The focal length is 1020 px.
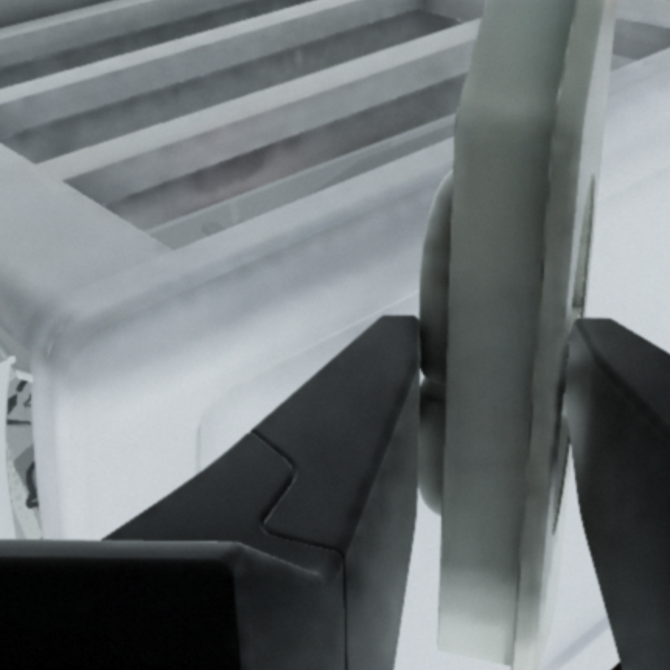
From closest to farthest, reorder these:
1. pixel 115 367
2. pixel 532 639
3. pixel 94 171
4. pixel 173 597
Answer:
pixel 173 597, pixel 532 639, pixel 115 367, pixel 94 171

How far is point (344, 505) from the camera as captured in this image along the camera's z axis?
2.59 inches

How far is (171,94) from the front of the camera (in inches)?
10.52

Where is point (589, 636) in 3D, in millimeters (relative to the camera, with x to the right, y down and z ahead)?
(72, 85, 285)

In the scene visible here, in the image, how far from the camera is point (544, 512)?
101 millimetres

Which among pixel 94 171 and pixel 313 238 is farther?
pixel 94 171

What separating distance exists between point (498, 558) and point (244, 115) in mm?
133

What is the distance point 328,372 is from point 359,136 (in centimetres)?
15.8

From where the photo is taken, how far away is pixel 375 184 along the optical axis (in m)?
0.18

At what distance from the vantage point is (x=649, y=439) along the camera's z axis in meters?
0.08

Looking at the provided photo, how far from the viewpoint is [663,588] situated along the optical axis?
0.08 metres

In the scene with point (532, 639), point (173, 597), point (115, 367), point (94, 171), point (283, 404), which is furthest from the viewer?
point (94, 171)

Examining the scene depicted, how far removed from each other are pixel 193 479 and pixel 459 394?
3.8cm

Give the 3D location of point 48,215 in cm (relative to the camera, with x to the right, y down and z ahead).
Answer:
(-5.0, -2.1, 18.1)

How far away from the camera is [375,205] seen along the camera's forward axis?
173 millimetres

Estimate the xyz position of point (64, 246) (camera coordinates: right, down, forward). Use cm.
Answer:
(-4.4, -1.5, 17.0)

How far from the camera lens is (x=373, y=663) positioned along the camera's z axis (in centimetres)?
7.8

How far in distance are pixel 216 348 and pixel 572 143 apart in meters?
0.09

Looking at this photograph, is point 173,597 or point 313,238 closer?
point 173,597

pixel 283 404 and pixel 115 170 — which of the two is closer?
pixel 283 404

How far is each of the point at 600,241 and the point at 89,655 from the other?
19.7 cm

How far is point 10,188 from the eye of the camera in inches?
7.61
